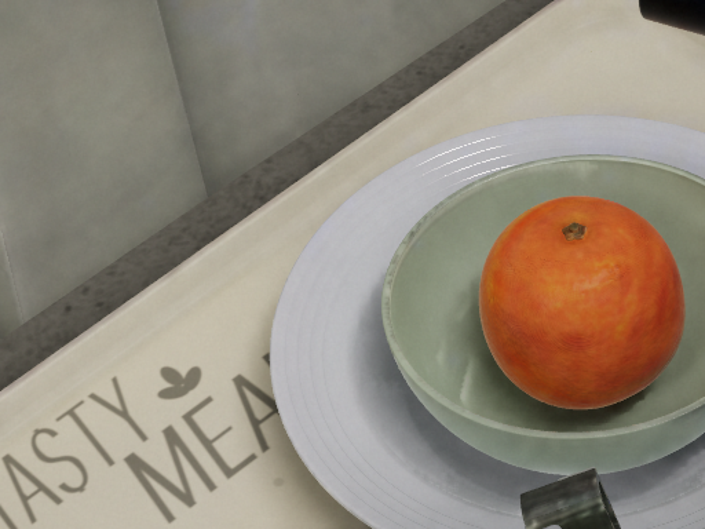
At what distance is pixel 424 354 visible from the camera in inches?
41.28

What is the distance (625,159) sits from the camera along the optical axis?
3.484 feet

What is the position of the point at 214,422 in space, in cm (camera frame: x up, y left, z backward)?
(-6.0, 5.3, -107.8)

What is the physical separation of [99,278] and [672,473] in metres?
0.255

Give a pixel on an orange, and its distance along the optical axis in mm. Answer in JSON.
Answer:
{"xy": [595, 269], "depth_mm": 1000}

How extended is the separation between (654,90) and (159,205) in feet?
0.694

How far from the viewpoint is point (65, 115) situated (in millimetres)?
1098

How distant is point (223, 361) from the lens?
109.8cm

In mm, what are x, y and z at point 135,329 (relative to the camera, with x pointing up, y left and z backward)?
(-26, 85, -1108)

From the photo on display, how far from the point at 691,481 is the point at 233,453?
0.175m

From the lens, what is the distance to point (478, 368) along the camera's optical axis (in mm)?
1065

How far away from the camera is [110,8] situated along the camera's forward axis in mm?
1085

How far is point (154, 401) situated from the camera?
108.8 cm

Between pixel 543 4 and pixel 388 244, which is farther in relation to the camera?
pixel 543 4

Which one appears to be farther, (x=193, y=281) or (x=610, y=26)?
(x=610, y=26)

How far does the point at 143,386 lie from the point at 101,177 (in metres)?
0.093

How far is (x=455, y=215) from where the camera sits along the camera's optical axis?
41.84 inches

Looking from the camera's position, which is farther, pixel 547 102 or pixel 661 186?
pixel 547 102
